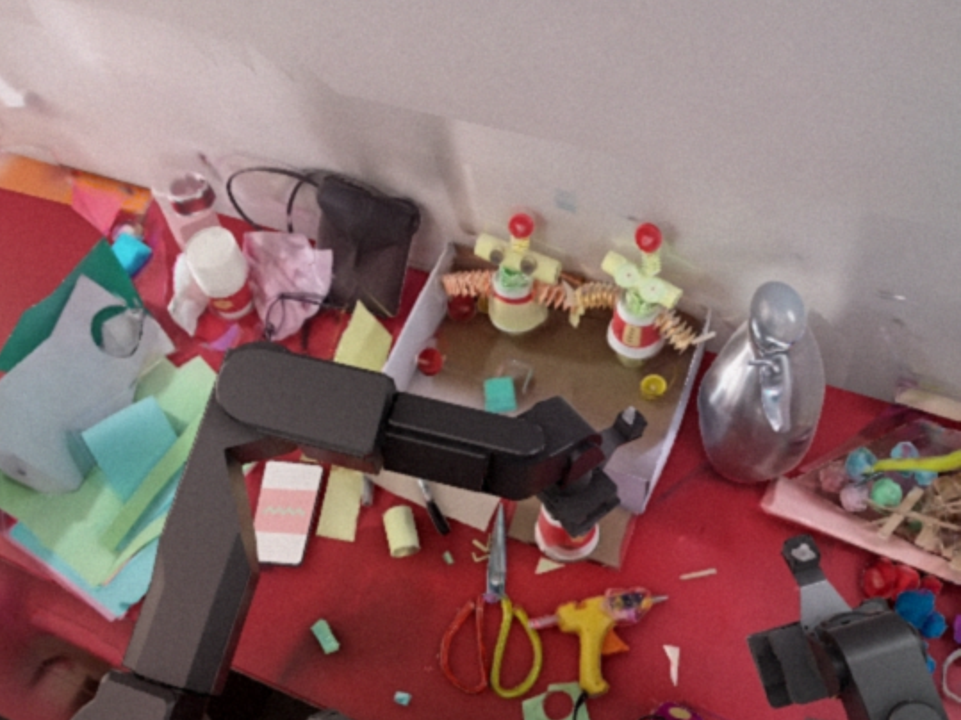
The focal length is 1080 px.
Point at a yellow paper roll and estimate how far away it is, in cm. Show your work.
Location: (393, 521)
Edge pixels: (395, 506), (406, 555)
Apparent size = sqrt((406 - 395)^2 + (555 - 506)^2) = 50 px
Physical size: about 6.4 cm
Depth = focal length * physical size / apparent size = 1080 * 6.4 / 50 = 138.2 cm
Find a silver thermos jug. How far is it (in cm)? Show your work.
Location: (763, 419)
Edge pixels: (697, 397), (821, 404)
Apparent size = sqrt((821 - 697)^2 + (404 - 397)^2) = 124 px
Physical size: about 14.8 cm
Depth = focal length * physical size / apparent size = 1080 * 14.8 / 124 = 128.9 cm
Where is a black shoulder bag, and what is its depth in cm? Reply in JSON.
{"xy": [352, 266], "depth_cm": 151.1}
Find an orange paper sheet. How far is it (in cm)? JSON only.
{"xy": [54, 186], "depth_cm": 180.3}
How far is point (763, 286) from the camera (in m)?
1.148
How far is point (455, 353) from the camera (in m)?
1.482
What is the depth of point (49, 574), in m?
1.404
